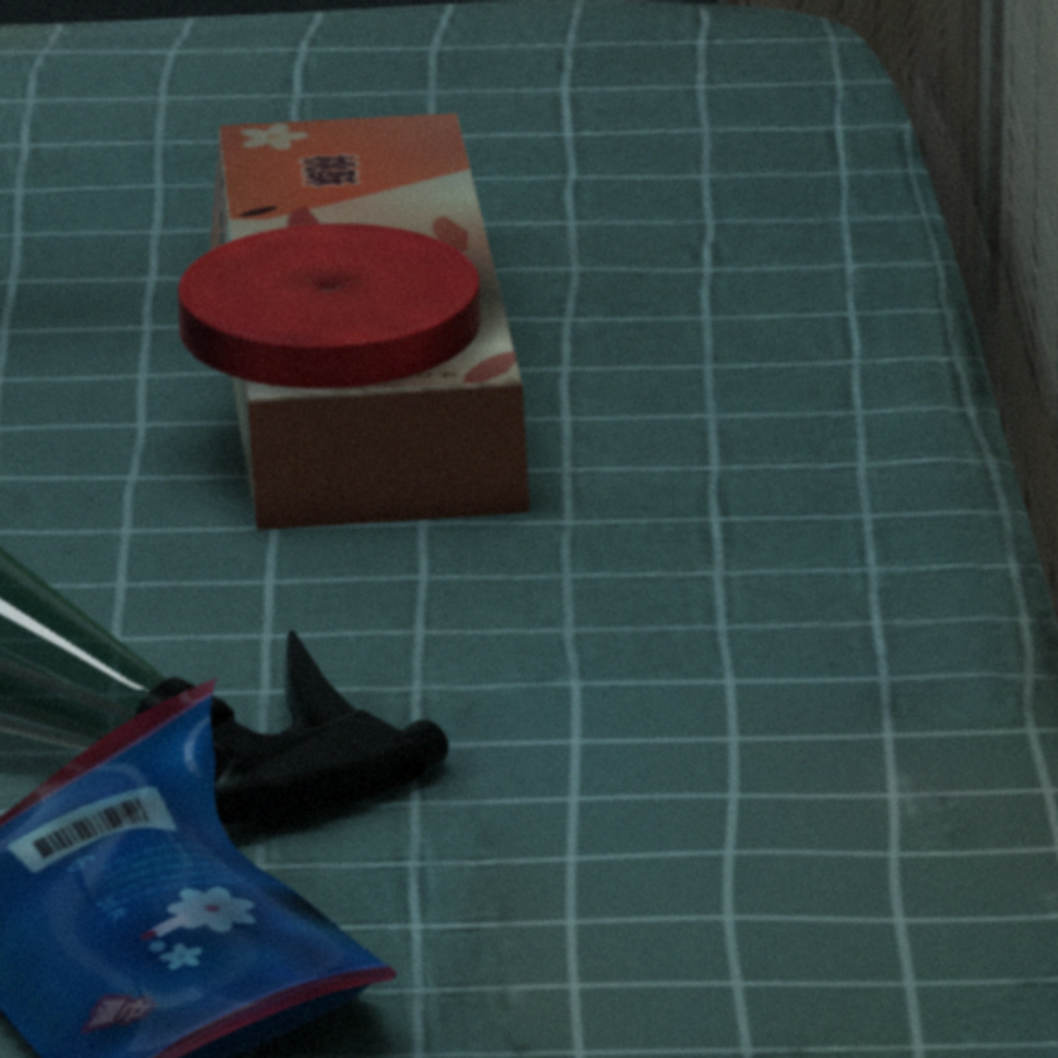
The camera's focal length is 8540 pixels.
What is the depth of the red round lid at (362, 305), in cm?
271.5
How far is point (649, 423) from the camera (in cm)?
277.8
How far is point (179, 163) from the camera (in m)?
2.984
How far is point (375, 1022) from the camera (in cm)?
243.2
